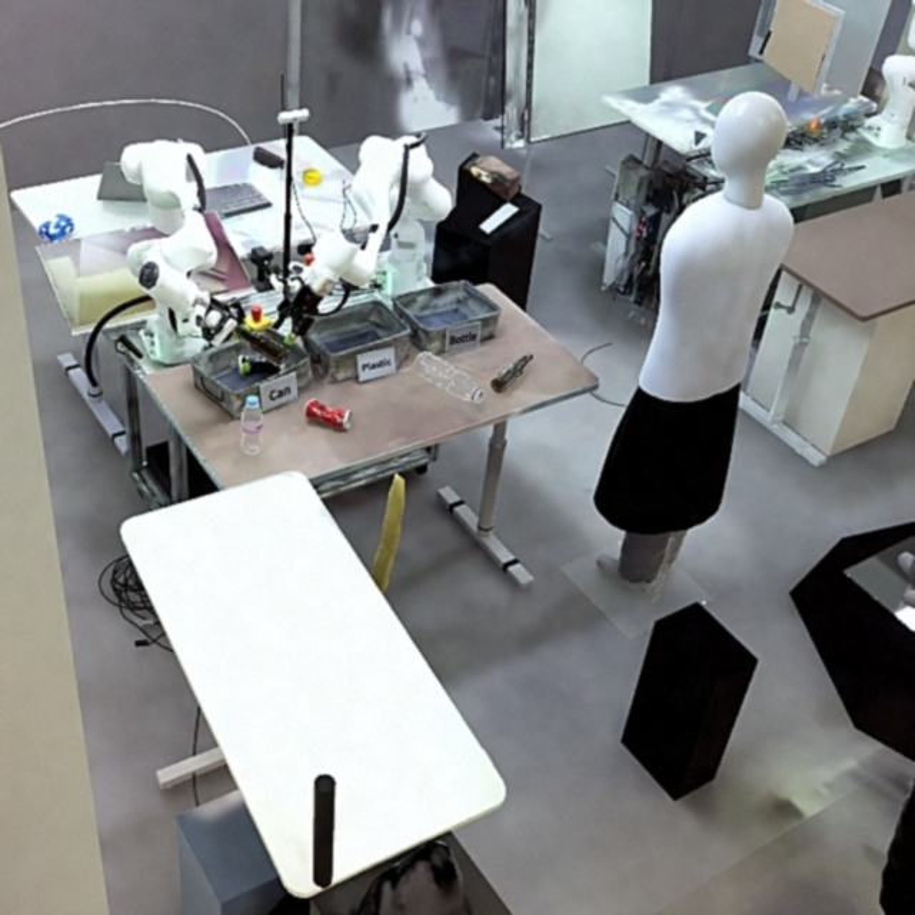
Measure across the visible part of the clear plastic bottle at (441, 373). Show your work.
Actual size: about 23.6 cm
Edge pixels: (416, 358), (483, 398)
Apparent size = sqrt((483 - 416)^2 + (398 - 358)^2) = 78 px
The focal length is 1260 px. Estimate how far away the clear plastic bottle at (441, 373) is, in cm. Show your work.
Depth = focal length * actual size / apparent size = 1260 * 23.6 / 78 = 381.2 cm
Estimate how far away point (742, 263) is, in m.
3.414
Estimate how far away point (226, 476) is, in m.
3.273
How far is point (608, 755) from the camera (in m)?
3.775
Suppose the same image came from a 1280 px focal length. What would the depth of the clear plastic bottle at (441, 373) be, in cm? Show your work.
Depth = focal length * actual size / apparent size = 1280 * 23.6 / 78 = 387.3 cm
